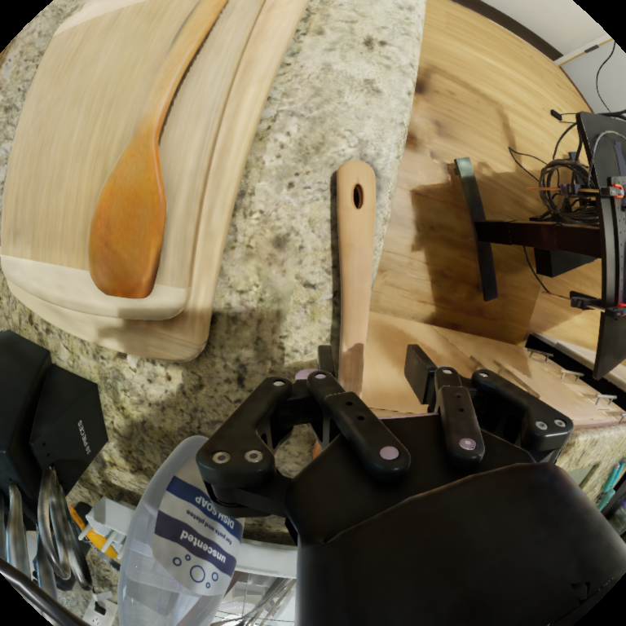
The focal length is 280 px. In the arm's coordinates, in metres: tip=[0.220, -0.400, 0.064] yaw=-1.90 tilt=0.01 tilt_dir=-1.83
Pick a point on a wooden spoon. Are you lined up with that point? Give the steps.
Wooden spoon: at (353, 279)
Going straight down, the gripper lands at: (356, 332)
Offset right in the image ≈ -0.003 m
Offset up in the image ≈ 0.041 m
Image right, in the arm's axes = (cos(yaw), sin(yaw)) = (cos(-1.90), sin(-1.90)) = (-0.323, -0.946)
Image up, in the arm's axes = (-sin(yaw), cos(yaw)) = (0.946, -0.323)
Move = offset right × image right + offset up × image up = -0.003 × (-0.323, -0.946) + 0.041 × (0.946, -0.323) = (0.040, -0.010) m
New position = tip + move = (0.220, -0.400) + (0.040, -0.010) = (0.260, -0.410) m
Distance to move = √(0.040² + (-0.010)²) = 0.041 m
Lined up (within 0.02 m)? 0.041 ≥ 0.02, so no
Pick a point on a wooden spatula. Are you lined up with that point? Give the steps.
Wooden spatula: at (131, 265)
Going straight down, the gripper lands at: (356, 332)
Offset right in the image ≈ -0.172 m
Offset up in the image ≈ 0.058 m
Image right, in the arm's axes = (cos(yaw), sin(yaw)) = (cos(-1.90), sin(-1.90)) = (-0.323, -0.946)
Image up, in the arm's axes = (-sin(yaw), cos(yaw)) = (0.946, -0.323)
Move = offset right × image right + offset up × image up = -0.172 × (-0.323, -0.946) + 0.058 × (0.946, -0.323) = (0.110, 0.144) m
New position = tip + move = (0.220, -0.400) + (0.110, 0.144) = (0.330, -0.256) m
Distance to move = √(0.110² + 0.144²) = 0.181 m
Lined up (within 0.02 m)? 0.181 ≥ 0.02, so no
